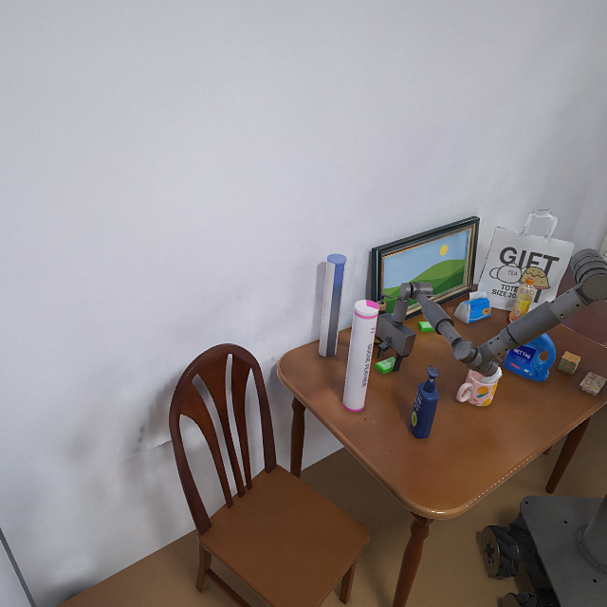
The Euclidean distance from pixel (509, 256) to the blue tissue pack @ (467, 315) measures 0.31 meters.
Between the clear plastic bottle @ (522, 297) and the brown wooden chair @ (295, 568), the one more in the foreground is the brown wooden chair.
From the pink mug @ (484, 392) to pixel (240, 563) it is 0.94 meters.
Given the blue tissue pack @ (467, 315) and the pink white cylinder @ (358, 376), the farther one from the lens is the blue tissue pack.
